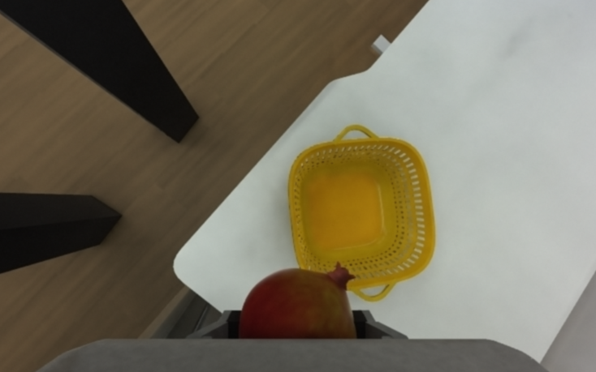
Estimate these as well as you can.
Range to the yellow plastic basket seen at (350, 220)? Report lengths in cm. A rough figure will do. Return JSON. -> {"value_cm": 43}
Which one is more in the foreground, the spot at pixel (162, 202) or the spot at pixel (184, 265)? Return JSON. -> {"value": "spot at pixel (184, 265)"}
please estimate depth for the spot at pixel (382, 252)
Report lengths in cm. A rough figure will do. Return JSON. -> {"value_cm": 41}
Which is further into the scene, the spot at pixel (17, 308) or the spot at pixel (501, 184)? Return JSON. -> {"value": "spot at pixel (17, 308)"}
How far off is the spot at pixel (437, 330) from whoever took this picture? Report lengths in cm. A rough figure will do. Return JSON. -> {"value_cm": 44}
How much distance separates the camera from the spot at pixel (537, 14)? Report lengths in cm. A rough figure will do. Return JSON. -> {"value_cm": 51}
